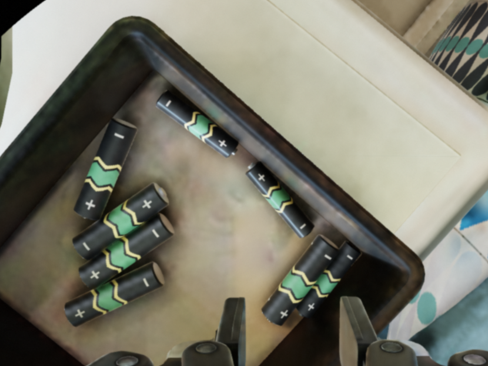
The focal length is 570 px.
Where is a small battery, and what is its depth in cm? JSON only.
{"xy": [297, 220], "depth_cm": 27.2}
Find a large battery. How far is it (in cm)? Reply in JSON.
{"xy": [135, 288], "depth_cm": 27.1}
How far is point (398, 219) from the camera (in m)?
0.311
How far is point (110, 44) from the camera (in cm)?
22.9
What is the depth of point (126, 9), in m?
0.293
